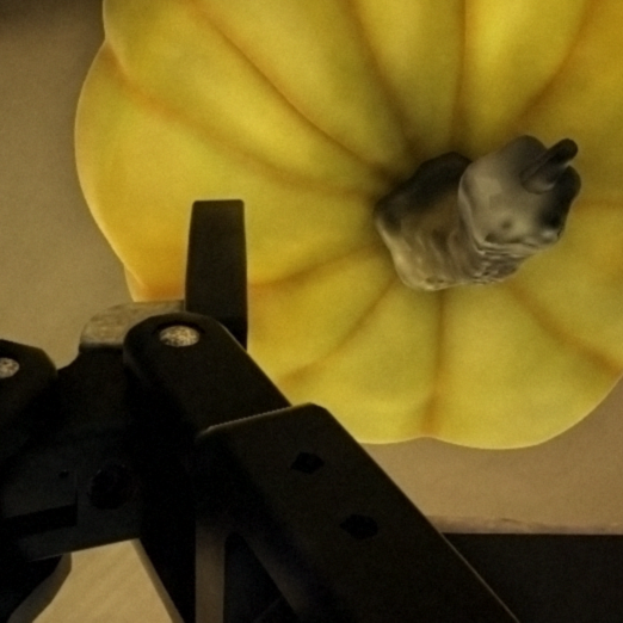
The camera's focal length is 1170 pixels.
How much should the end effector move right or left, up or down, and forward or back to get to the spot at pixel column 549, row 269?
[A] right by 1 inch, down by 1 inch, forward by 1 inch
[B] left by 1 inch, down by 1 inch, forward by 1 inch
Answer: A
What is the Euclidean distance from the gripper fingertips to the spot at pixel column 464, row 510?
[A] 6 inches
[B] 13 inches
Answer: A
